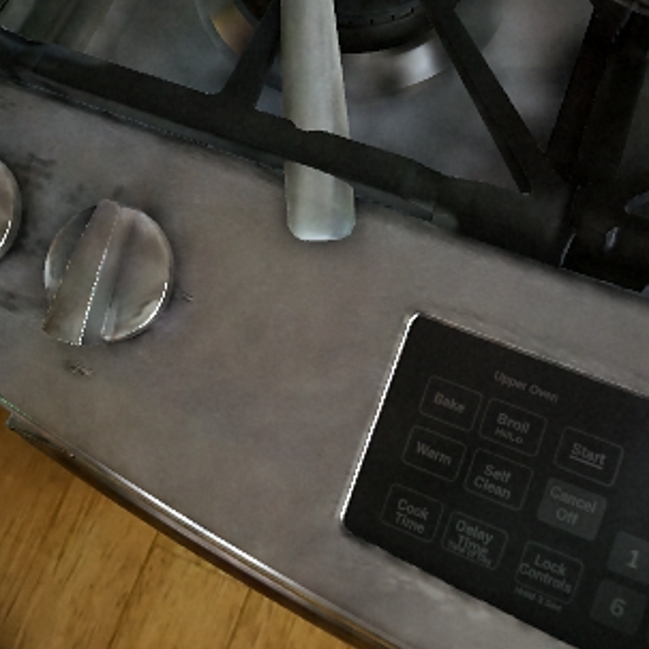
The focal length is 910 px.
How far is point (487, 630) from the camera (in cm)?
31.3
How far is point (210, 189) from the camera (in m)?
0.354
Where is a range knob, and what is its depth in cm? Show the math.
Location: (110, 294)
Edges: (105, 344), (114, 201)
Apparent size = √((114 - 105)² + (344 - 201)²) = 143 px
Real size ≈ 5.6 cm
Distance = focal length × real size / apparent size = 910 × 5.6 / 143 = 35.6 cm
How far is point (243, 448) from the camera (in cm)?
33.9
